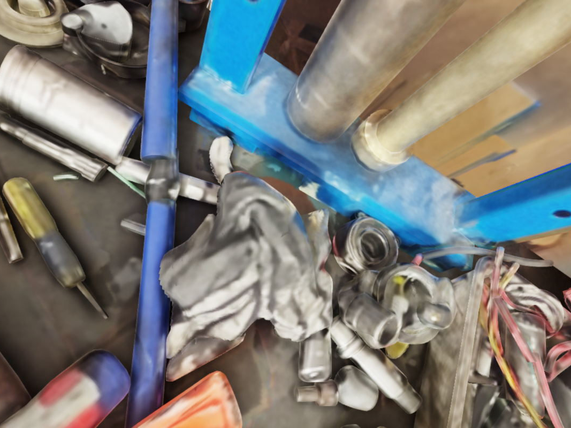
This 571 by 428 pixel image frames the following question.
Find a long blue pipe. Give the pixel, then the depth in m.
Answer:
(152, 298), 0.178 m

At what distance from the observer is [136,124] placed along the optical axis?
0.642ft

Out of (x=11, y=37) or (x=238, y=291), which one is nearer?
(x=238, y=291)

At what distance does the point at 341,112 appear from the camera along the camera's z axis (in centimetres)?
21.0

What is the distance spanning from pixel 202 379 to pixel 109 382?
0.047 metres

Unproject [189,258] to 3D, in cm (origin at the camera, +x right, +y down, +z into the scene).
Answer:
(-5.3, 2.4, 16.6)

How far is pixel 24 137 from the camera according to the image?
0.189 meters

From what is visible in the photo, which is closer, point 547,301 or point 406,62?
point 406,62

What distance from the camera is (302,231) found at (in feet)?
0.594

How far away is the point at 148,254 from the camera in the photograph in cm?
18.5

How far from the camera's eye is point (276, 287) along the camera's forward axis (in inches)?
7.03

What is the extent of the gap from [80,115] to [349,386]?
9.91 inches

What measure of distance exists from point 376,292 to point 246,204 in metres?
0.121

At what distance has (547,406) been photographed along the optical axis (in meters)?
0.206

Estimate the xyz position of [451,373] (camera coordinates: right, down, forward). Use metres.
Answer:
(0.125, 0.121, 0.233)

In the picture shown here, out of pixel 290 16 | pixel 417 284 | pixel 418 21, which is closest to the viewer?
pixel 418 21

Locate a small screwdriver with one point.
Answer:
(37,231)

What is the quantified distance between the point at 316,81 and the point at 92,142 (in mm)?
152

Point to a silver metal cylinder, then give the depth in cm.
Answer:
(120,125), 19.2 cm

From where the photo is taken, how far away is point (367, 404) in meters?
0.214
